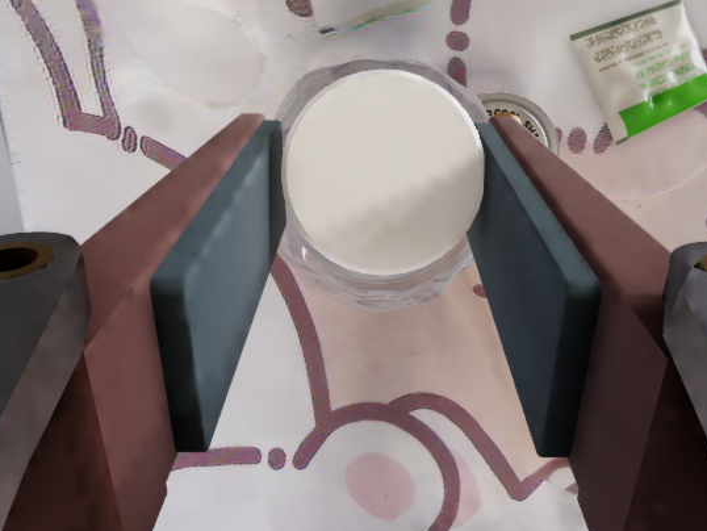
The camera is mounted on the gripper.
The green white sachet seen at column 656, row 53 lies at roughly 366 mm from the camera.
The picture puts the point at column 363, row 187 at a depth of 92 mm.
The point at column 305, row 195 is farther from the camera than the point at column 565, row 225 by 30 mm.
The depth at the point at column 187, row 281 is 54 mm.
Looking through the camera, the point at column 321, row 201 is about 93 mm away.
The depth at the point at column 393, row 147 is 91 mm.
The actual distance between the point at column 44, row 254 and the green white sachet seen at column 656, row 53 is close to 403 mm.
